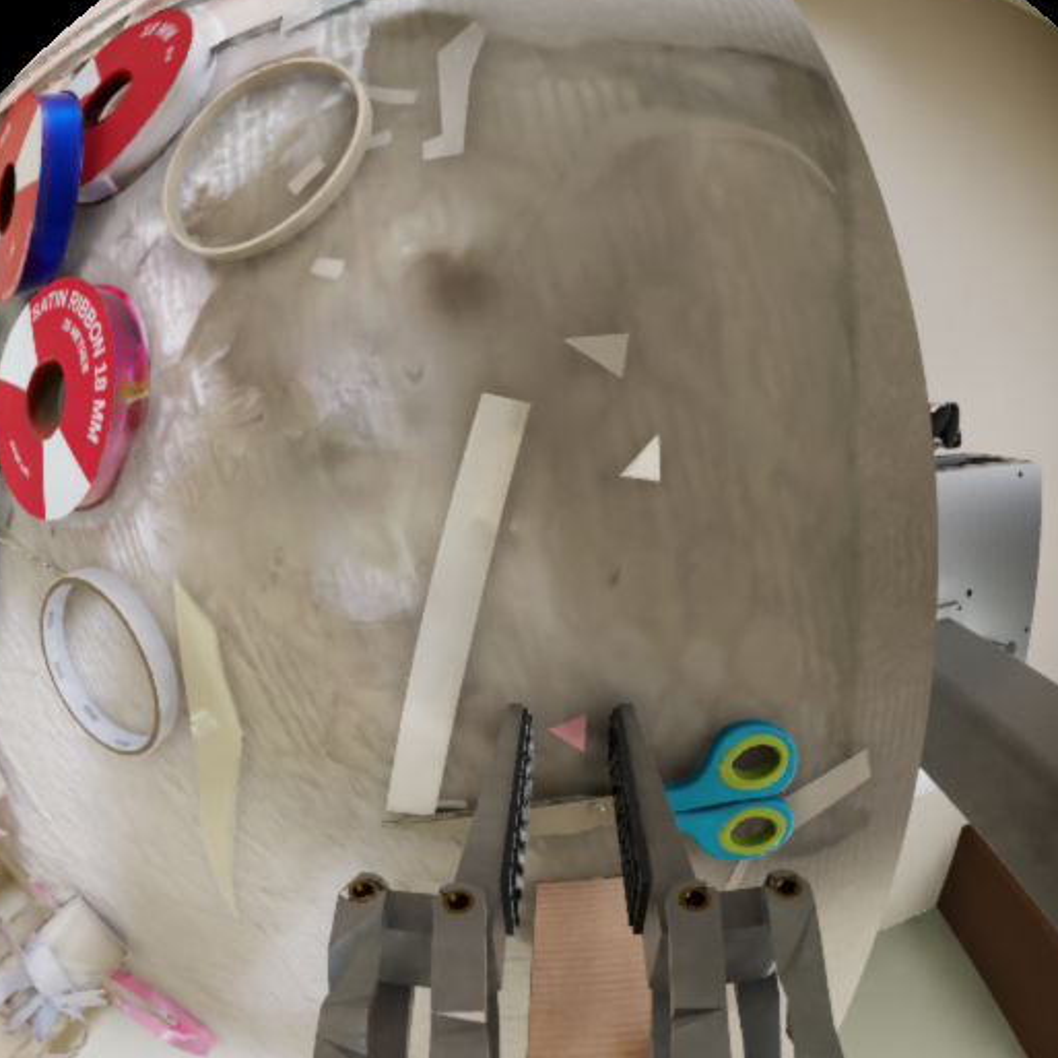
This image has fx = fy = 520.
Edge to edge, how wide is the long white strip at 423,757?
1.6 cm
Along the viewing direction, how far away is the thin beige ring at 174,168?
10.0 cm
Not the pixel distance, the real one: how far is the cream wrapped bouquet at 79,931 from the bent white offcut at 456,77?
55.4 cm
